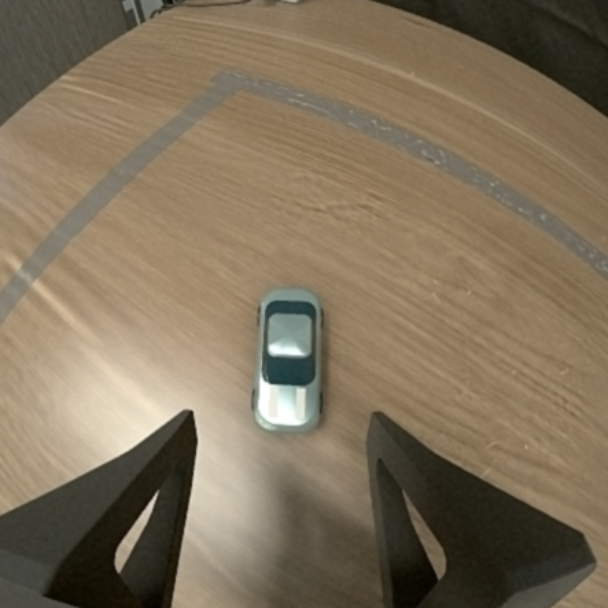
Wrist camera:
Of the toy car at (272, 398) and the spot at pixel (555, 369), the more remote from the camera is the spot at pixel (555, 369).
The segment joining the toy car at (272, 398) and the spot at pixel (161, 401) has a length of 6 centimetres.
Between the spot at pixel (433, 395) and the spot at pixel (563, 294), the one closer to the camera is the spot at pixel (433, 395).
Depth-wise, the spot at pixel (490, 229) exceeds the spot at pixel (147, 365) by 5 centimetres.
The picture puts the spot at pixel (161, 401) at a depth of 17 centimetres.
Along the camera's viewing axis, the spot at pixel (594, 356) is 19 centimetres out.
